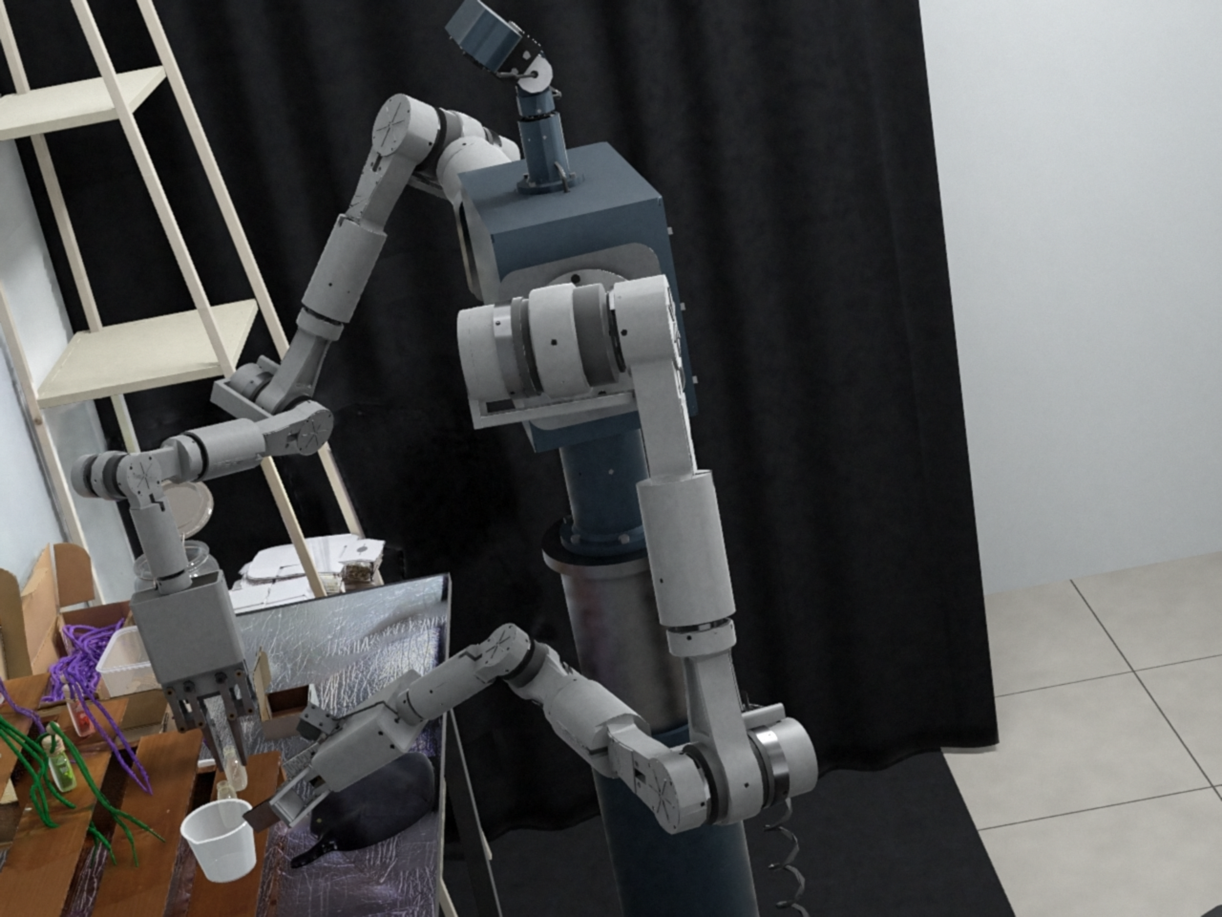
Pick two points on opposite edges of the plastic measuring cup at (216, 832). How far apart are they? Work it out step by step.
Real span ~ 8.3 cm
Endpoints: (214, 801), (221, 882)
Apparent span = sqrt((221 - 214)**2 + (882 - 801)**2) = 81 px
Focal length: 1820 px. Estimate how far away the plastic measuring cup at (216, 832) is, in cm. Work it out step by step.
Depth = focal length * real span / apparent span = 1820 * 8.3 / 81 = 186.5 cm
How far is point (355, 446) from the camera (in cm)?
296.4
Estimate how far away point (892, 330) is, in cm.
295.6
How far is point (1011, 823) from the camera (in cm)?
303.1
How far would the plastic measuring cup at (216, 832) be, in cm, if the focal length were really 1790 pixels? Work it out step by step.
Depth = focal length * real span / apparent span = 1790 * 8.3 / 81 = 183.4 cm
